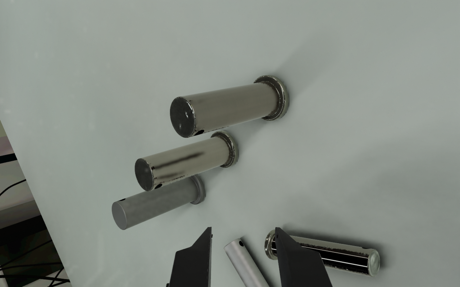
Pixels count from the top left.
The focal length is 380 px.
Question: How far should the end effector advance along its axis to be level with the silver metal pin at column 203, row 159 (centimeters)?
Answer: roughly 6.4 cm

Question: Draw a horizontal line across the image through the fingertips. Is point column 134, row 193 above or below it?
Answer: above

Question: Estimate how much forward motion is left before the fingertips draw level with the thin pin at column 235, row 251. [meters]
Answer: roughly 0.072 m

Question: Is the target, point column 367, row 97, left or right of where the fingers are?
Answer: right

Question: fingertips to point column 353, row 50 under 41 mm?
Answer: nope

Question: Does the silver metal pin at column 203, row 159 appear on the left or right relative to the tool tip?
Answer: left

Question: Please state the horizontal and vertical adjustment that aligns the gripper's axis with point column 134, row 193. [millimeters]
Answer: left: 99 mm, down: 53 mm

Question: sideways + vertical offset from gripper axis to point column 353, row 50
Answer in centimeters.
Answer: right: 5.1 cm, up: 8.3 cm

